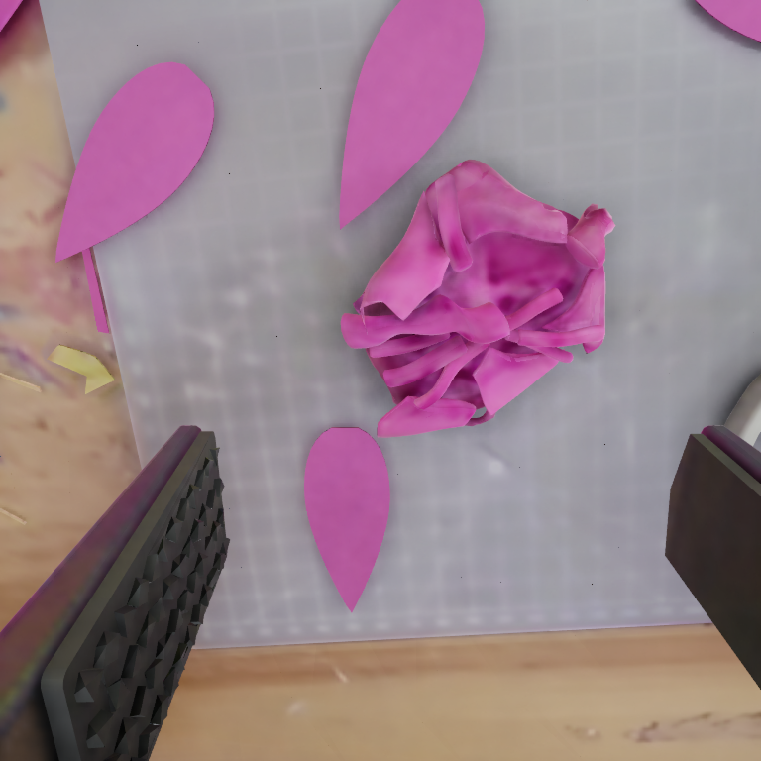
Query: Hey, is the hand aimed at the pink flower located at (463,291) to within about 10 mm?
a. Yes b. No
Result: b
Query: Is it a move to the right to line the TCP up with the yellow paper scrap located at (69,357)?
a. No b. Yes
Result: a
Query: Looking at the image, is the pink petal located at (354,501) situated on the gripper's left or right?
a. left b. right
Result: a
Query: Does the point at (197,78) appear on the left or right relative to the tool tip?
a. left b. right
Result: a
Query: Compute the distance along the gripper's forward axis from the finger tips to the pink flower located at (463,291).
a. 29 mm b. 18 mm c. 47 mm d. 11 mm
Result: c
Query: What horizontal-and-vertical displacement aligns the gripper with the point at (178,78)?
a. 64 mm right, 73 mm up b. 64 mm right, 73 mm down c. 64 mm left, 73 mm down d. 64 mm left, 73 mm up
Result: d
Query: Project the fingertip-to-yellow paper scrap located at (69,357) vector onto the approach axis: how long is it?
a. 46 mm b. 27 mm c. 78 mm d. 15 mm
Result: c
